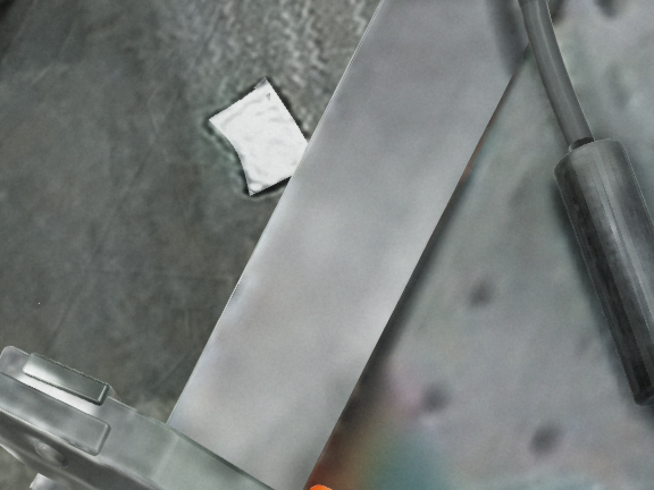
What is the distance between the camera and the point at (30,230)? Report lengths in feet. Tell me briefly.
4.1 ft, roughly.
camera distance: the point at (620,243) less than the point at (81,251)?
yes
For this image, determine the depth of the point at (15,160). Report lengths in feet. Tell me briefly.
4.2 ft or so.
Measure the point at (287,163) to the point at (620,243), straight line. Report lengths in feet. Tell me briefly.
Roughly 2.8 ft in a straight line.
